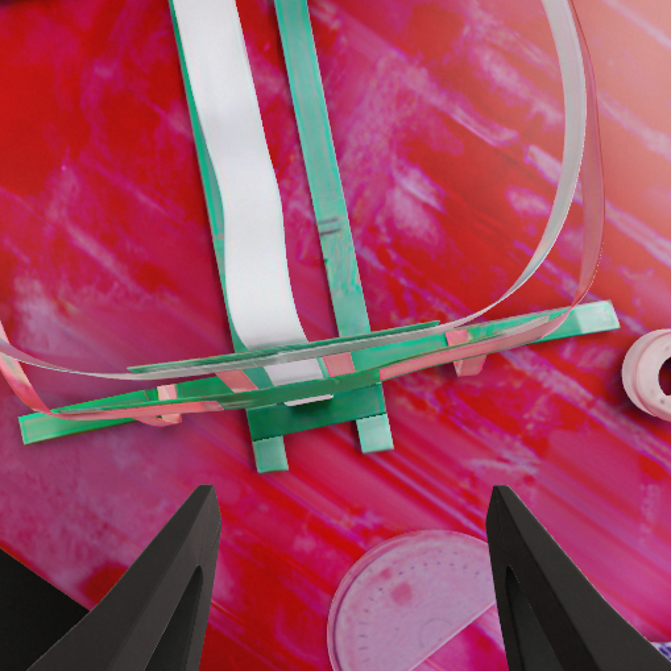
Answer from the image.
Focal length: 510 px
What's the camera depth reading for the translucent protractor at (372, 599)? Use a full sentence. The distance between the lens and the translucent protractor at (372, 599) is 25.7 centimetres.
Between the surface at (202, 562) and the surface at (149, 389), which is further from where the shot was taken? Use a full sentence. Given the surface at (149, 389) and the surface at (202, 562), the farther one from the lens is the surface at (149, 389).
From this vantage point, how far off is the surface at (508, 418)? Use a full sentence. The depth at the surface at (508, 418) is 24.8 centimetres.
dist the translucent protractor at (372, 599) to the surface at (95, 139)? Use a full sentence. The distance from the translucent protractor at (372, 599) to the surface at (95, 139) is 26.3 centimetres.
